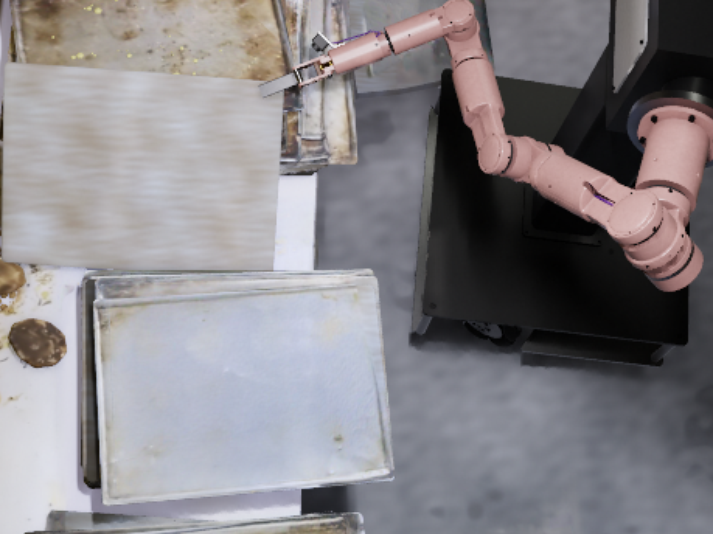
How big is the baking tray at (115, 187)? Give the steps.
True size ~ 42.9 cm
Opposite edges: (3, 162), (279, 178)
Size in the image = sqrt((279 - 3)**2 + (178 - 162)**2) = 276 px
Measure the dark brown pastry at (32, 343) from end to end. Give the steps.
True size ~ 8.3 cm
Opposite edges: (10, 343), (66, 343)
Size in the image = 66 - 10 = 56 px
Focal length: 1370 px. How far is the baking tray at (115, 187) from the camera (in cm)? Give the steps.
Distance = focal length * true size / size in the image = 1370 * 42.9 / 276 = 212.9 cm
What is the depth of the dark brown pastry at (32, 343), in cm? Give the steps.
Distance = focal length * true size / size in the image = 1370 * 8.3 / 56 = 203.1 cm
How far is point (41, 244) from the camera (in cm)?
216.9
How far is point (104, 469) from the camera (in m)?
2.039
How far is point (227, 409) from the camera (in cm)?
210.8
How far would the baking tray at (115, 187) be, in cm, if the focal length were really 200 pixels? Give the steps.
Distance = focal length * true size / size in the image = 200 * 42.9 / 276 = 31.1 cm
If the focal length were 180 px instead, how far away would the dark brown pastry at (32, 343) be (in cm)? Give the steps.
Distance = focal length * true size / size in the image = 180 * 8.3 / 56 = 26.7 cm
